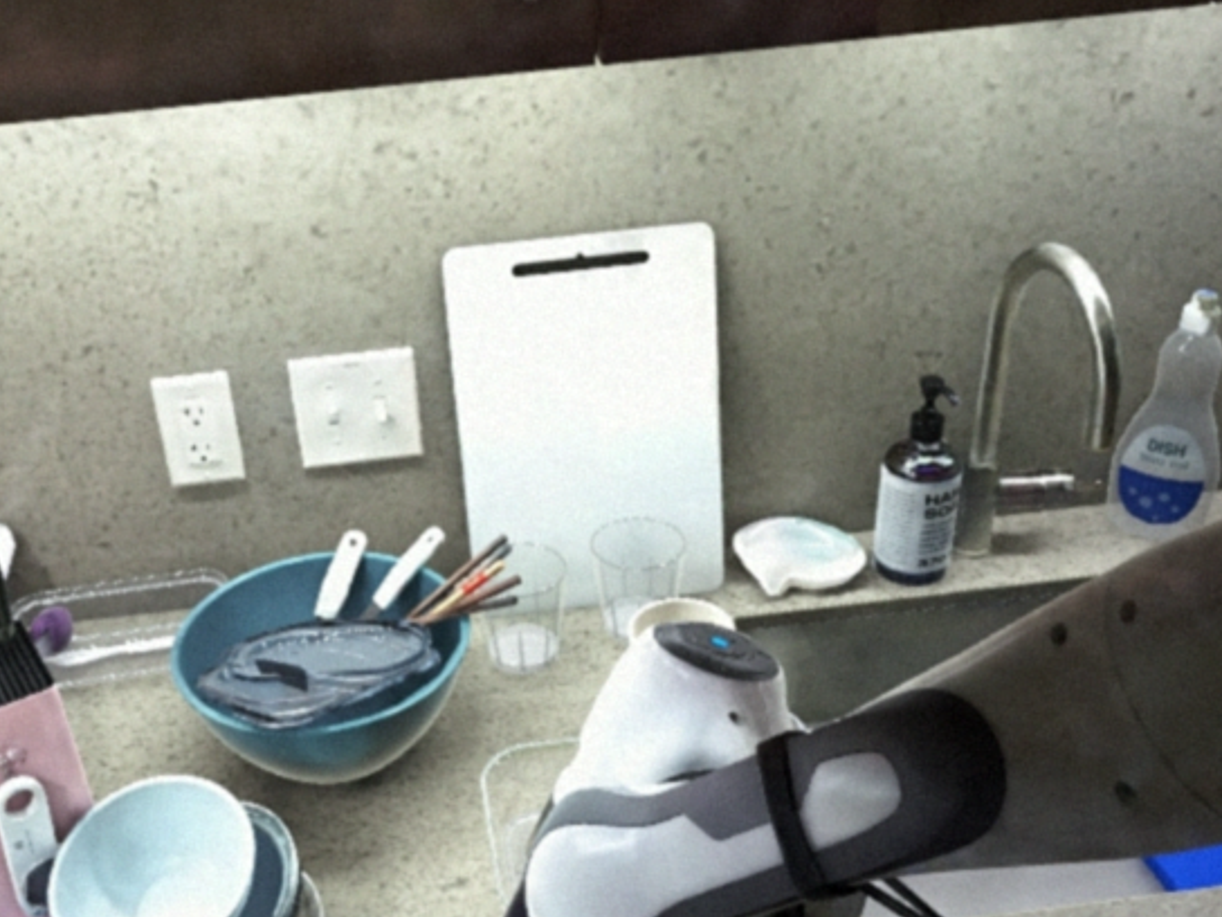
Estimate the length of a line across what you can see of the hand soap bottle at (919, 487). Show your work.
Physical span ≈ 21.6 cm
Edge pixels: (908, 586), (932, 375)
Span in the image = sqrt((932 - 908)^2 + (586 - 375)^2) = 212 px
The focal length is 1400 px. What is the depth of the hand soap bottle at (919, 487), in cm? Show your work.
Depth = focal length * physical span / span in the image = 1400 * 21.6 / 212 = 142.6 cm
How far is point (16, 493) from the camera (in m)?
1.353
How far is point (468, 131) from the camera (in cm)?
121.1
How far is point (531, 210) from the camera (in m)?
1.255
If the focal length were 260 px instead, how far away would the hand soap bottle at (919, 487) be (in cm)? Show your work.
Depth = focal length * physical span / span in the image = 260 * 21.6 / 212 = 26.5 cm
